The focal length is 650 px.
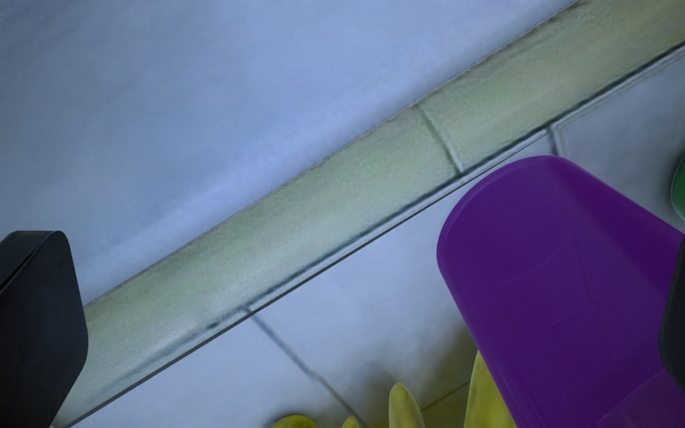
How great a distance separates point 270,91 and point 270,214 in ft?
0.140

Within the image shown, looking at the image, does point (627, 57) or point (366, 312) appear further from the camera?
point (366, 312)

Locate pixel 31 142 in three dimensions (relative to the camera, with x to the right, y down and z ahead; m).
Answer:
(-0.117, -0.027, 0.244)

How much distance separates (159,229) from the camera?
0.199 m

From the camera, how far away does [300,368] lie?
0.228m

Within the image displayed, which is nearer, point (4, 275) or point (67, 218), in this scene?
point (4, 275)

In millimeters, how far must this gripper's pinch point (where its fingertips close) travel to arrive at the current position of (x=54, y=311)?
47

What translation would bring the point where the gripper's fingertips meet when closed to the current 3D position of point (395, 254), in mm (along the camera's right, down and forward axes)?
(13, 7, 104)

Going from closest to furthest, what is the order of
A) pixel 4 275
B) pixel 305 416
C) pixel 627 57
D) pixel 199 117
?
pixel 4 275, pixel 627 57, pixel 199 117, pixel 305 416

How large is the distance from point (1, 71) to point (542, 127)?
0.226m

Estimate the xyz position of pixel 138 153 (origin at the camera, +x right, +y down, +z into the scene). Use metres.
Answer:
(-0.068, -0.020, 0.219)

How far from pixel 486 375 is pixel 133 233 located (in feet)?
0.439

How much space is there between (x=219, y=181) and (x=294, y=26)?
0.066 metres

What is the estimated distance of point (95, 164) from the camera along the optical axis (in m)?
0.223

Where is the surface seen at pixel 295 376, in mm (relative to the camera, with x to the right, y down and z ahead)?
(-17, 57, 230)

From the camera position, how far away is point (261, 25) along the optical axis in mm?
235

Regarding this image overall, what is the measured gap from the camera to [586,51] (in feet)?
0.635

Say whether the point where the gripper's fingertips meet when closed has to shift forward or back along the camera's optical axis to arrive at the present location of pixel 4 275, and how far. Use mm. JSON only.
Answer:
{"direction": "back", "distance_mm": 30}

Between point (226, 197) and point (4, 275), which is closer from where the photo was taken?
point (4, 275)

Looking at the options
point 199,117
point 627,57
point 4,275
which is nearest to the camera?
point 4,275

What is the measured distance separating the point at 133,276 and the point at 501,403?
0.141 meters

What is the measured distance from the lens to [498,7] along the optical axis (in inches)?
7.83

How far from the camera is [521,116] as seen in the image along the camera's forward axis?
0.643 feet

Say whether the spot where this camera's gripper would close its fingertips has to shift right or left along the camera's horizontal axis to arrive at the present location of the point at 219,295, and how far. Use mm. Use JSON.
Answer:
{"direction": "left", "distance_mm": 42}

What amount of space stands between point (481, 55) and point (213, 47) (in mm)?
98

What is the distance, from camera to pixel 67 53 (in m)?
0.270

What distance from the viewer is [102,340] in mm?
197
